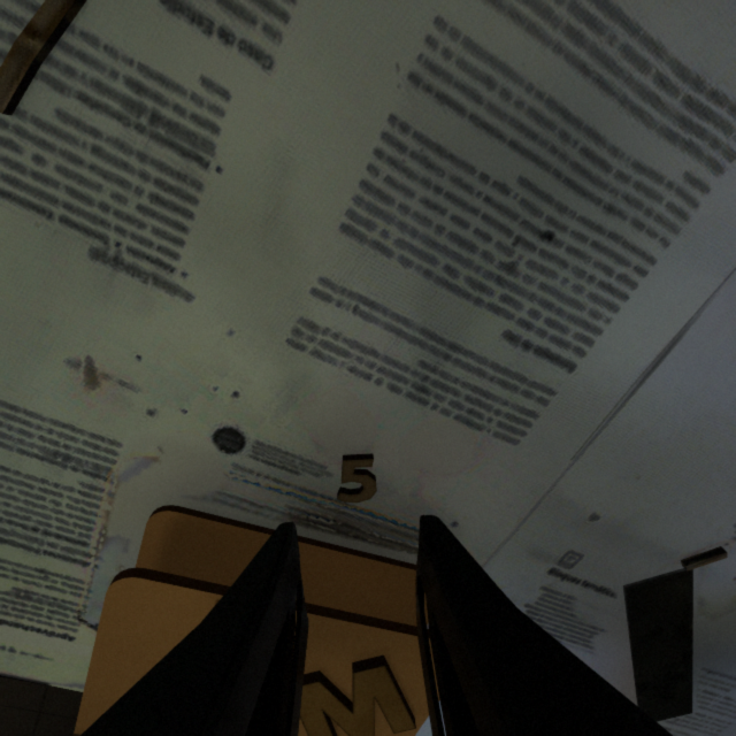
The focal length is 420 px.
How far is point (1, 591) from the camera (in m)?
0.14
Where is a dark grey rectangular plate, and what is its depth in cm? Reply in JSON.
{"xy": [661, 697], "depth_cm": 18.0}
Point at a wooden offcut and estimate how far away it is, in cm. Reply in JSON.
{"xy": [53, 12], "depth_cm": 7.4}
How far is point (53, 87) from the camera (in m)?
0.08
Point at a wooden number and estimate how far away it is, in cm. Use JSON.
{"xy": [365, 477], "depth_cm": 12.0}
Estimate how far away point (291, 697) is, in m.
0.07
